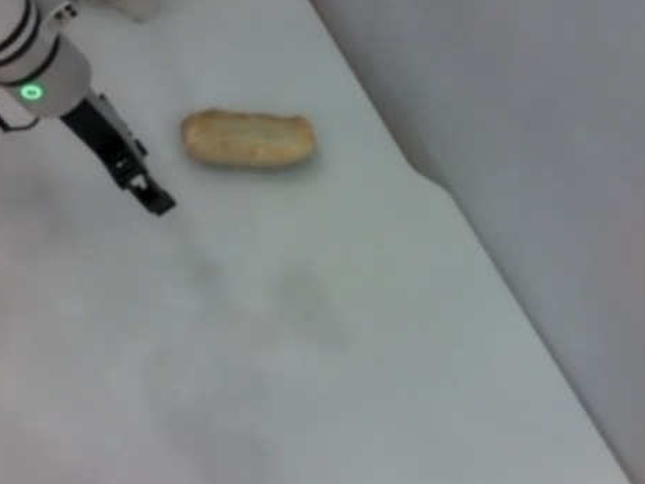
Q1. Camera distance of point (500,322) in m? Number only.
A1. 0.965

Q2. Can you estimate how far point (609,174) is from point (251,472) in m? Number only.
A2. 0.396

Q3. I need to know which is nearer the camera, point (183,195) or point (251,472).
A3. point (251,472)

Q4. the depth at point (328,13) in m? Number only.
A4. 1.258

Q5. Report the depth value at point (563,147). Answer in m. Number only.
A5. 0.840

Q6. Guess how far point (609,174) is from the lens. Answer in m. Number only.
A6. 0.789

